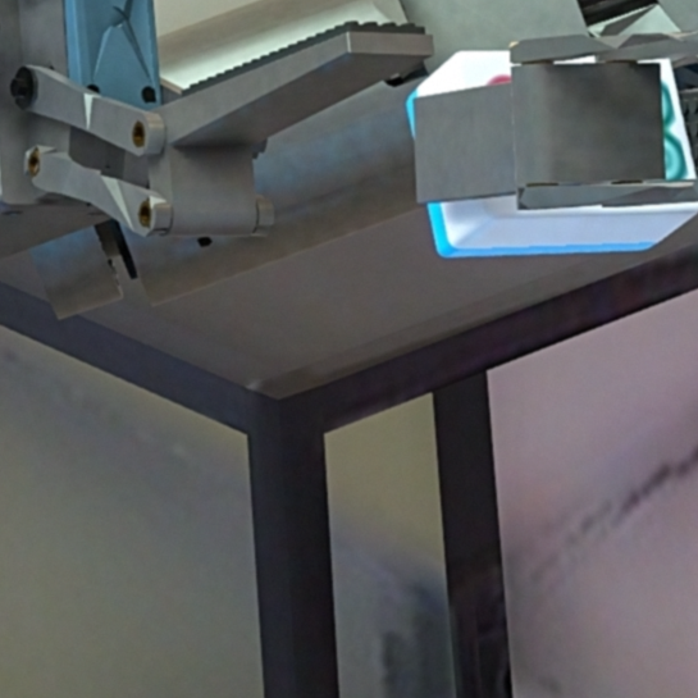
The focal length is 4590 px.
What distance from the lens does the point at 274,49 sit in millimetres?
1265

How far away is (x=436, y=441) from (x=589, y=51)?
1969mm

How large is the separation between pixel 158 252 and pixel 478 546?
1.559 metres

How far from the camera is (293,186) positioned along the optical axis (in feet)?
4.149

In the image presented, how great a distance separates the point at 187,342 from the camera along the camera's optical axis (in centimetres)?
214.8

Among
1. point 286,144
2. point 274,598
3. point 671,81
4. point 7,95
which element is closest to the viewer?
point 671,81

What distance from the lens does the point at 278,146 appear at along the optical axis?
1.260m

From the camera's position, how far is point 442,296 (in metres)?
2.220

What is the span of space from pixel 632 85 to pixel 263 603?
1284mm

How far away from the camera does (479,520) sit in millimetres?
2810

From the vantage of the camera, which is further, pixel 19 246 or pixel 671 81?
pixel 19 246

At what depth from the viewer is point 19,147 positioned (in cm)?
109.5

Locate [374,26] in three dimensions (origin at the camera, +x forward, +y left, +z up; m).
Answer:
(0.980, -0.005, 0.069)

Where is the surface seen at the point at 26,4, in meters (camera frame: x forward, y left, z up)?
(1.097, 0.077, 0.082)

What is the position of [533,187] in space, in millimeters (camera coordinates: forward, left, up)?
(848, -34, 30)

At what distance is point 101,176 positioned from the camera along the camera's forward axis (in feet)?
3.475

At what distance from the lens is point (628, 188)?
0.834 m

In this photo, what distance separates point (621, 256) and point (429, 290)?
9.4cm

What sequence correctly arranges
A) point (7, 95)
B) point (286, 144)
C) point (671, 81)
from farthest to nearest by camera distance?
point (286, 144)
point (7, 95)
point (671, 81)

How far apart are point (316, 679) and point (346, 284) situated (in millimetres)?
216

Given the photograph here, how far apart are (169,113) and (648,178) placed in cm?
20.7

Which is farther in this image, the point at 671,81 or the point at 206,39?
the point at 206,39

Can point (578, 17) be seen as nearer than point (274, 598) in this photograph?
Yes
